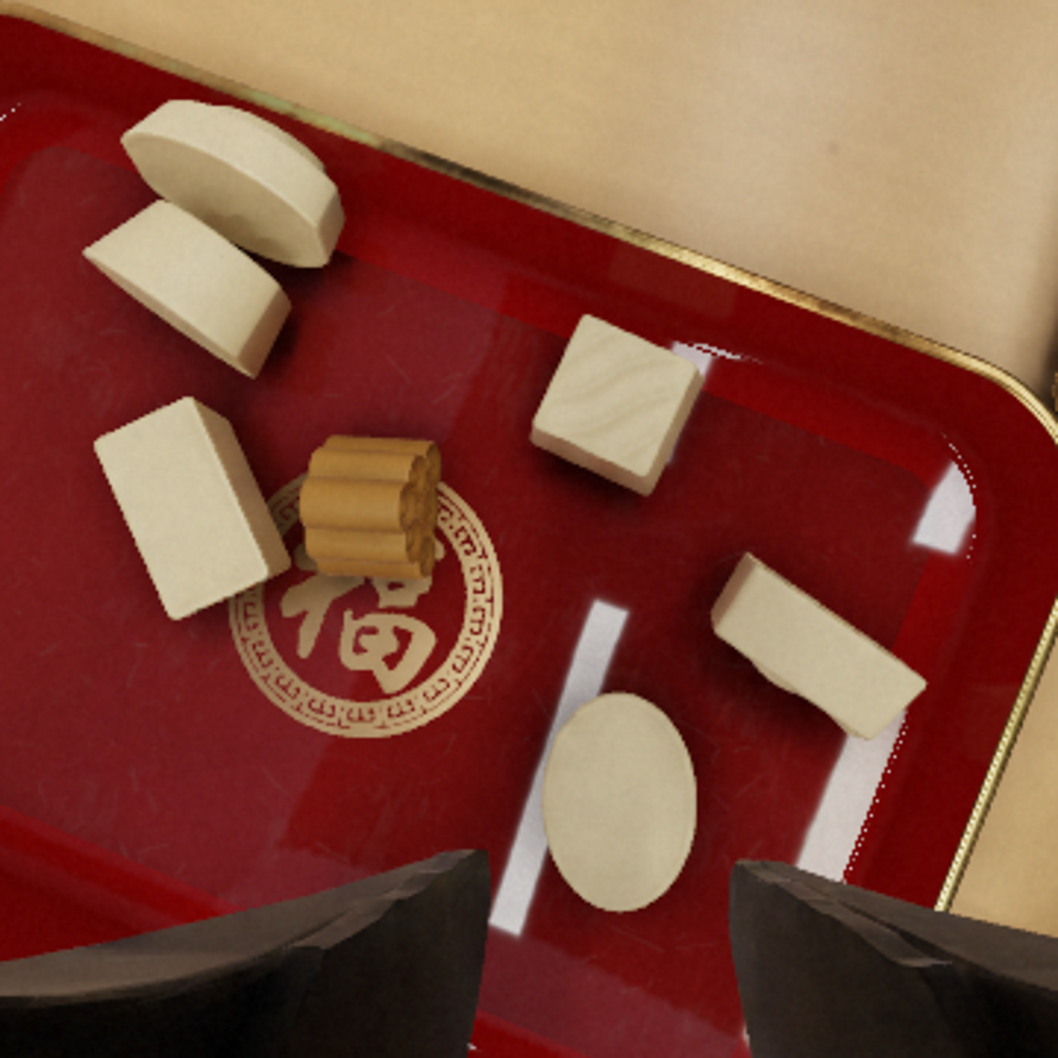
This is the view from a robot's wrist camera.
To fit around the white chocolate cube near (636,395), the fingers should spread 25 millimetres.
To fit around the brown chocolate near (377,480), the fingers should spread 26 millimetres.
